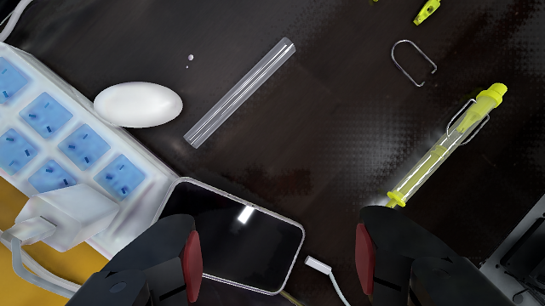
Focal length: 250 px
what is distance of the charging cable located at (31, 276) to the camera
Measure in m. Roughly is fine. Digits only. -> 0.14
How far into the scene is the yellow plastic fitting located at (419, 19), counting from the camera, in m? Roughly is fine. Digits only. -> 0.28
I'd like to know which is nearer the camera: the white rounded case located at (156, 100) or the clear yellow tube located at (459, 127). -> white rounded case
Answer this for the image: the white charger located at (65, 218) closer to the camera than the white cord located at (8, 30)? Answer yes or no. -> yes
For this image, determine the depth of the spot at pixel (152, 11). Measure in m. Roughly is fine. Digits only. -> 0.26
